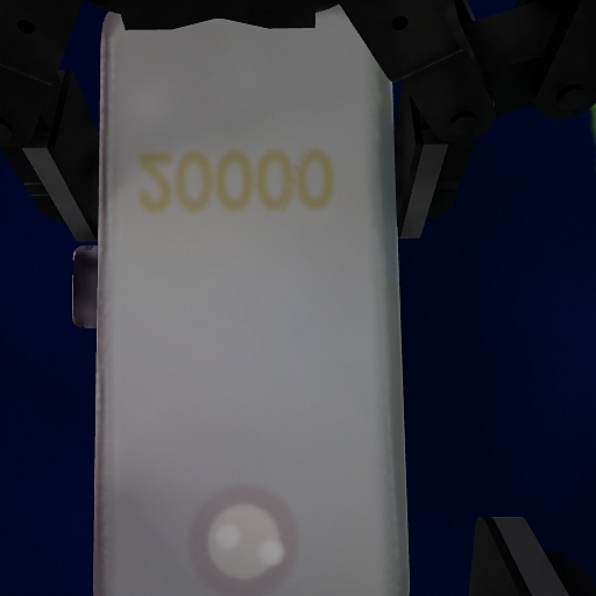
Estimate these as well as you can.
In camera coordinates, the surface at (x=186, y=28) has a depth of 147 millimetres.
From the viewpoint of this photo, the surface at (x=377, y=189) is 143 millimetres away.
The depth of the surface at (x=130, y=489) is 137 millimetres.
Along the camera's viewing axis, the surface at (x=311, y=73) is 146 millimetres out.
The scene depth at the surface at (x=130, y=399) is 139 millimetres.
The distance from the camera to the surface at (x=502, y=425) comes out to 289 millimetres.
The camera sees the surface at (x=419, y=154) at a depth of 125 millimetres.
